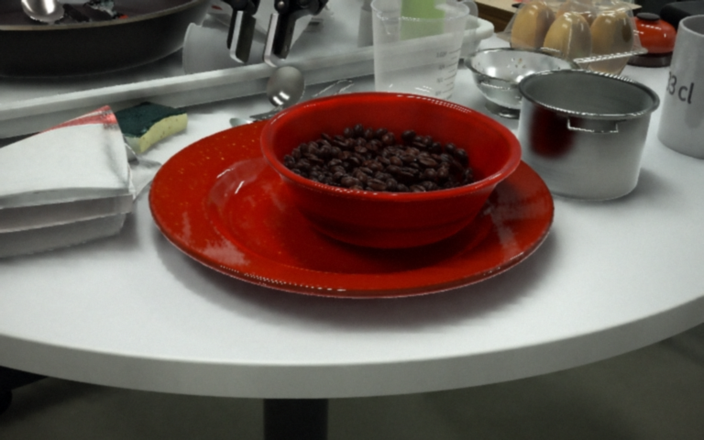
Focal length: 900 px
[request] how far away is the red bowl at (326, 115) from the camera in this shot
Tell me briefly.
[reply] The depth is 62.1 cm.
[request] Need the closer of the steel pot at (599, 140) and the metal utensil at (290, 90) to the camera. Tell me briefly.
[reply] I'd say the steel pot.
[request] Report the depth value at the spot at pixel (306, 43). Tell me briefly.
[reply] Estimated at 91.8 cm.
[request] How far away does the spot at pixel (511, 410) sit from the point where this was shot? Tell me briefly.
[reply] The depth is 155.6 cm.
[request] Could you estimate how far the spot at pixel (546, 120) is from the camera? Tell me briefly.
[reply] 61.4 cm from the camera.
[request] Looking at this photo, what's the depth of the spot at pixel (617, 164)? Tell me briefly.
[reply] Its depth is about 61.6 cm.
